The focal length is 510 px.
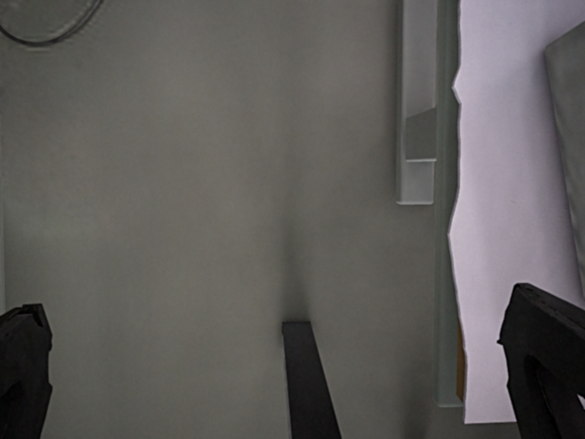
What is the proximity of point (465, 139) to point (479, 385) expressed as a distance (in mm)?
198

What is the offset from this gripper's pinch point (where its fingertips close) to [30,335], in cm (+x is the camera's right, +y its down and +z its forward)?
(-4.5, 0.1, -0.8)

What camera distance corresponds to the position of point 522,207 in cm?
40.4

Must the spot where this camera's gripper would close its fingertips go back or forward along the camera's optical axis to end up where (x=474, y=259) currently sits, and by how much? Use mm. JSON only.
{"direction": "forward", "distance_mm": 305}

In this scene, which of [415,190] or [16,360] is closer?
[16,360]

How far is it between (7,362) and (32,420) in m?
0.015

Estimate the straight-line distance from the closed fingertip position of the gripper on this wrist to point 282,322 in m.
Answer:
0.913

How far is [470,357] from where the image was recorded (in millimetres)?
414

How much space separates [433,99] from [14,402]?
0.933 m

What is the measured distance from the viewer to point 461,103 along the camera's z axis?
1.293 ft

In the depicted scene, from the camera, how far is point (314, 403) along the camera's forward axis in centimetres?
65.4

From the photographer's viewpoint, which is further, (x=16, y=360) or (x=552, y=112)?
(x=552, y=112)

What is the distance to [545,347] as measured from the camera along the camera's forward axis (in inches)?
3.40

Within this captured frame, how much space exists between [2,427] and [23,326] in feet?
0.056

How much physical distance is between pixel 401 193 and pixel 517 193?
54.9 cm

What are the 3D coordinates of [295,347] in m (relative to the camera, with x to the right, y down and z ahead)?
(0.004, 0.215, 0.856)

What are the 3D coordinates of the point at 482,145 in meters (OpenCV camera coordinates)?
(0.147, -0.057, 0.397)

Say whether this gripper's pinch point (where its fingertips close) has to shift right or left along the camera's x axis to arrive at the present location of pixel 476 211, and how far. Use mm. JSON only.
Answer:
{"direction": "right", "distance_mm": 148}

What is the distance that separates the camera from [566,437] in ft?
0.285

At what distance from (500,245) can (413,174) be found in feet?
1.816

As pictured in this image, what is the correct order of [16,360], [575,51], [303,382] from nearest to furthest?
1. [16,360]
2. [575,51]
3. [303,382]

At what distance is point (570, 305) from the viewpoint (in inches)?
3.49

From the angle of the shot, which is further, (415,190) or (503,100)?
(415,190)

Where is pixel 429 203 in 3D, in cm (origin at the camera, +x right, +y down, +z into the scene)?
(25.6, -3.1, 95.5)

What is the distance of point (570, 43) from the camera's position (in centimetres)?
35.7

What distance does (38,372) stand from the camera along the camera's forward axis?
0.315 ft

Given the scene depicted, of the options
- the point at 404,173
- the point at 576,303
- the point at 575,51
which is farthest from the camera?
the point at 404,173
